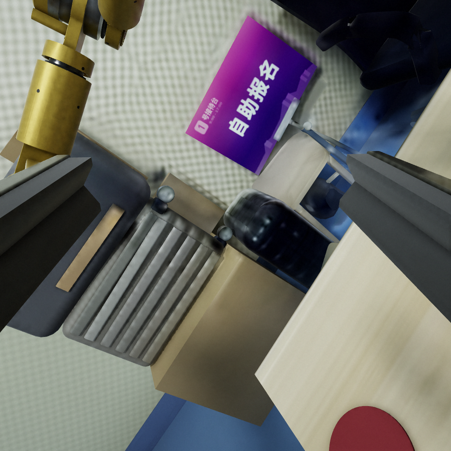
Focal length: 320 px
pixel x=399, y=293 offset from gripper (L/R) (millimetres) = right: 216
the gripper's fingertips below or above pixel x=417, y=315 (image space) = above
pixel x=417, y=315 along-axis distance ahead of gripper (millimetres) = 135
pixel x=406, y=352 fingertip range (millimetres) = 324
